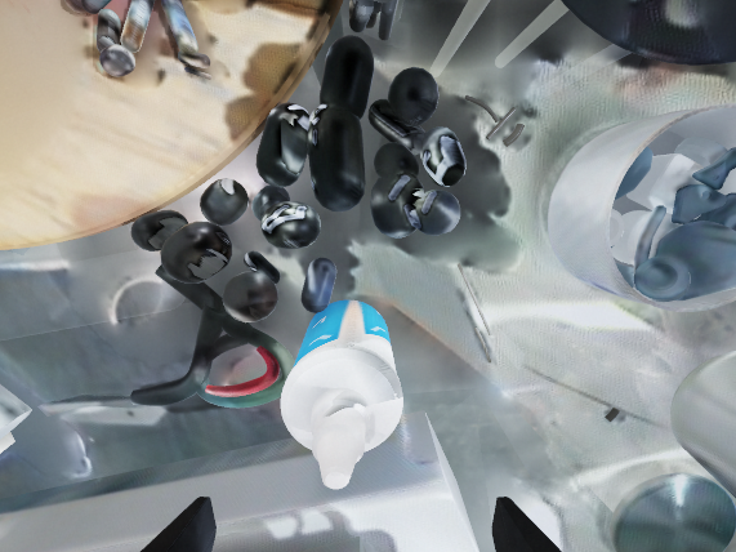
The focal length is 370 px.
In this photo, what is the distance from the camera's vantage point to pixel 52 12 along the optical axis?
15.7 cm

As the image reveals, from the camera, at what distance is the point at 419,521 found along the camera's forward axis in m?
0.17

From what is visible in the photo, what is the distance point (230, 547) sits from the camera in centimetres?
17.1

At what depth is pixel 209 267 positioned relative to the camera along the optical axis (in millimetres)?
172

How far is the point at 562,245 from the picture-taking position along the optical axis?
7.22 inches

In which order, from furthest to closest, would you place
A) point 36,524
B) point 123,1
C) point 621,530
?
point 621,530
point 36,524
point 123,1

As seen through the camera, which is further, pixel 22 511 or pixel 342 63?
pixel 22 511

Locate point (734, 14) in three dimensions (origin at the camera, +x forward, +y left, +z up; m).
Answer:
(0.173, -0.164, 0.117)

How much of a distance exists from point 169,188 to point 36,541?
19.0 cm

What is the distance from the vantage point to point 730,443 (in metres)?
0.18

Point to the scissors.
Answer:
(264,387)

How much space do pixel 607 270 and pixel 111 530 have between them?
0.26 metres

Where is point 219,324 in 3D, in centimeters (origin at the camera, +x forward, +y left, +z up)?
(19.1, 7.6, -2.5)

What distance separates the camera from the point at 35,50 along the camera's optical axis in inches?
6.29

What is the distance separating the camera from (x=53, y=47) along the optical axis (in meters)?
0.16

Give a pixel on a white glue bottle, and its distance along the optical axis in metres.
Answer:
(321, 372), 0.134 metres

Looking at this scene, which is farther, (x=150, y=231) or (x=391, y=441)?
(x=391, y=441)

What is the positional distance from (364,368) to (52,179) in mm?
167

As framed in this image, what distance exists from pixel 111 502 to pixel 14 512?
2.57 inches
